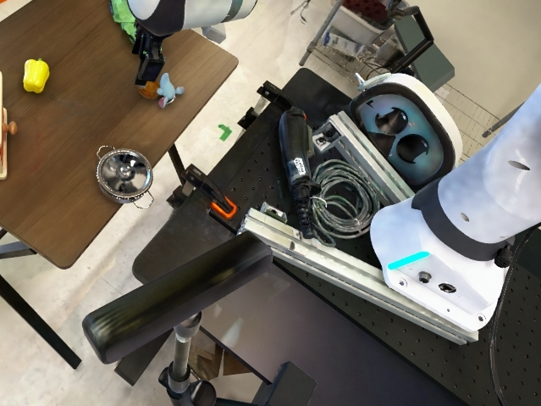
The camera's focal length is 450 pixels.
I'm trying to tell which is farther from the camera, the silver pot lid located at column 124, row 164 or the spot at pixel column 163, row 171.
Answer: the spot at pixel column 163, row 171
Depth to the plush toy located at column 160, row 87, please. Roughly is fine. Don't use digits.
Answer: thirty-five inches
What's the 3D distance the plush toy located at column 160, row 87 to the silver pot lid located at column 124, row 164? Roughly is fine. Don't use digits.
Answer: eight inches
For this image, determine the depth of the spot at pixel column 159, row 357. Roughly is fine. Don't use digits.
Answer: fifty-three inches
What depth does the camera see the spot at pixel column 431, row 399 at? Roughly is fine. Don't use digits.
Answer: thirty inches
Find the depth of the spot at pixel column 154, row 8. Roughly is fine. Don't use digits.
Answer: twenty inches
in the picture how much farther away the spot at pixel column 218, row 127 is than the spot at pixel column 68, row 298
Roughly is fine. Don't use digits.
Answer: twenty-one inches
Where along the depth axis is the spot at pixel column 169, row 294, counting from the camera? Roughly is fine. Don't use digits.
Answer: fourteen inches
